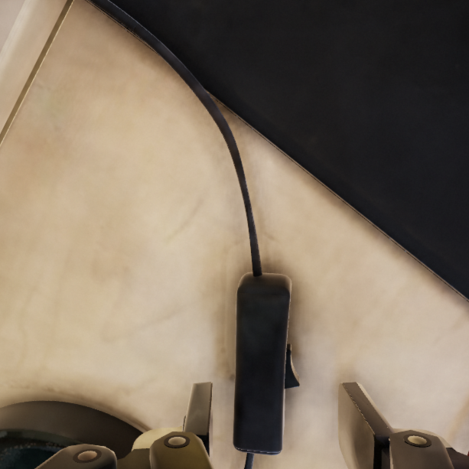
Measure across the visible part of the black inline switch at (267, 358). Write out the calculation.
Physical size ≈ 5.8 cm
Edge pixels: (265, 454), (269, 273)
Apparent size = √((269 − 265)² + (454 − 273)²) = 181 px
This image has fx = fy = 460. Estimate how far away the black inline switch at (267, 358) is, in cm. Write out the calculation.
Distance = focal length × physical size ÷ apparent size = 460 × 5.8 ÷ 181 = 14.7 cm
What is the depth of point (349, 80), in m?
0.132
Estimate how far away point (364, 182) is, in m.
0.138
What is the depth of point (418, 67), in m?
0.128
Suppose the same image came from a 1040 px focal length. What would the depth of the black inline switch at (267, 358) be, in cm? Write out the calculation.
Distance = focal length × physical size ÷ apparent size = 1040 × 5.8 ÷ 181 = 33.3 cm
